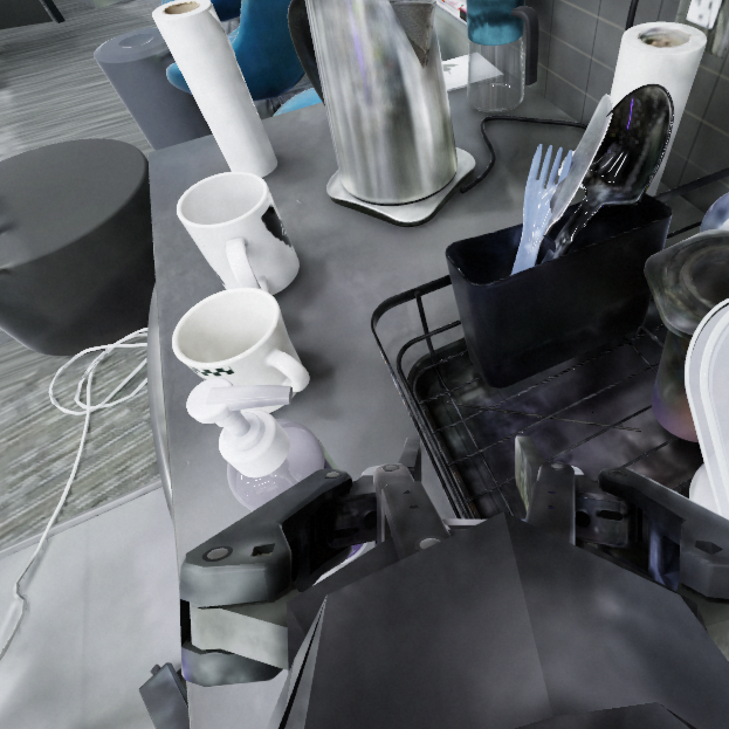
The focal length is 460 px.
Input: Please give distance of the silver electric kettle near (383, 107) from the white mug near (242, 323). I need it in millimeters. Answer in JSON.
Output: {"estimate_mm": 259}
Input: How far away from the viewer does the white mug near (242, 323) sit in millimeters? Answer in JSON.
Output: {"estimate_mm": 447}
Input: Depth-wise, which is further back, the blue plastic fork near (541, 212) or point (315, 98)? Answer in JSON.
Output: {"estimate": "point (315, 98)"}
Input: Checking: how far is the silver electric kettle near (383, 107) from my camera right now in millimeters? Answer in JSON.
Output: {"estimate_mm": 444}
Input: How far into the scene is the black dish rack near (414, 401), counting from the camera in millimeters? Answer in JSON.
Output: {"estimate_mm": 321}
